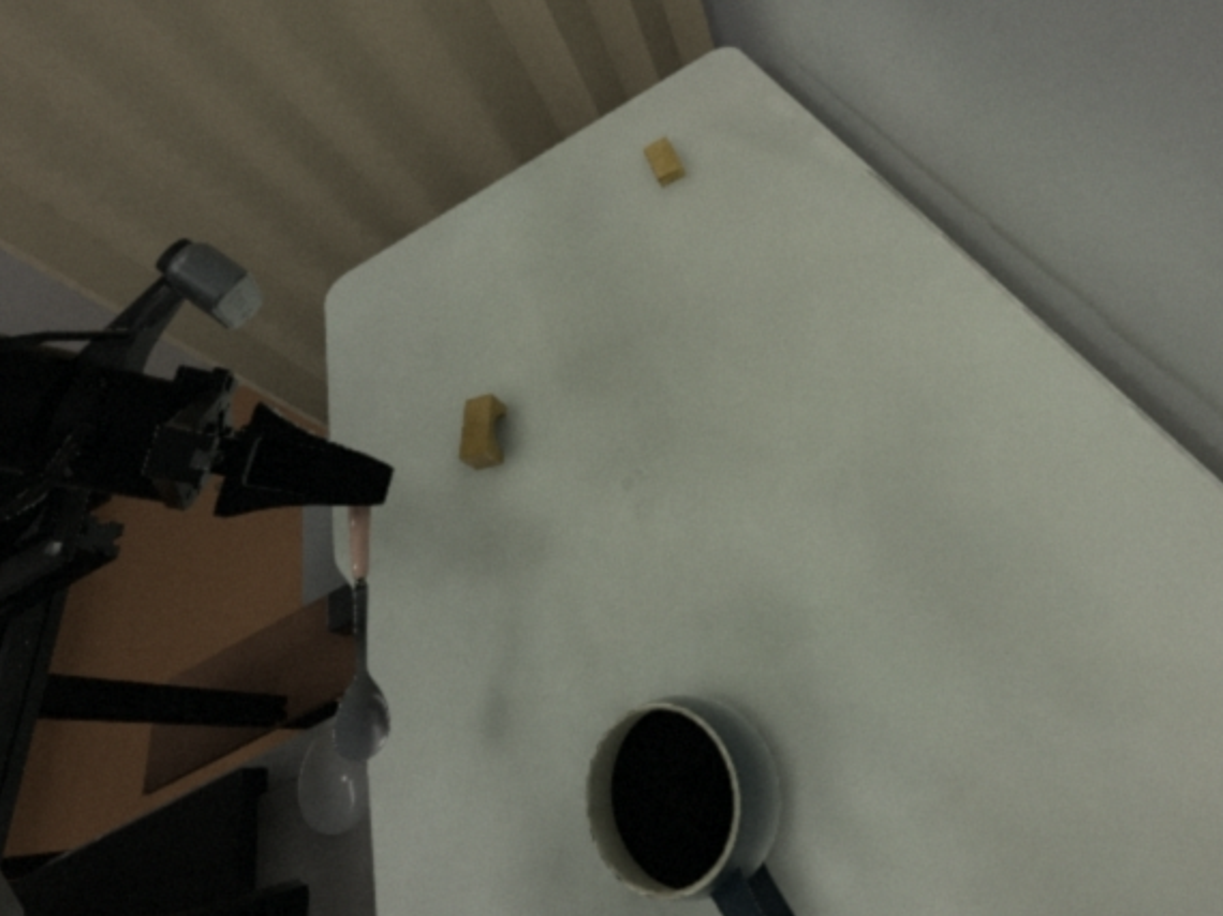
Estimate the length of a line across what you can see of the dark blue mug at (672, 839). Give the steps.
True size: about 9.2 cm
Edges: (599, 851), (778, 823)
Size in the image = sqrt((778 - 599)^2 + (851 - 823)^2) = 181 px
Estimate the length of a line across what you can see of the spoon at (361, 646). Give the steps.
True size: about 13.0 cm
Edges: (361, 506), (361, 761)
Size in the image = 761 - 506 = 255 px
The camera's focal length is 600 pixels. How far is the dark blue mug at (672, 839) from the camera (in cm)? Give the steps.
Depth = focal length * true size / size in the image = 600 * 9.2 / 181 = 30.5 cm
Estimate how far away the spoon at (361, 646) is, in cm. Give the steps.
Depth = focal length * true size / size in the image = 600 * 13.0 / 255 = 30.6 cm
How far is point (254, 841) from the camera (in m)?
0.700
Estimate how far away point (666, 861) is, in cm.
30.3
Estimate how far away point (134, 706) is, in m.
0.633
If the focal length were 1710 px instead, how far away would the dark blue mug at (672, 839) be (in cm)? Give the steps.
Depth = focal length * true size / size in the image = 1710 * 9.2 / 181 = 86.9 cm
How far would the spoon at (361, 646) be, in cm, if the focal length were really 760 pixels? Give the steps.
Depth = focal length * true size / size in the image = 760 * 13.0 / 255 = 38.7 cm
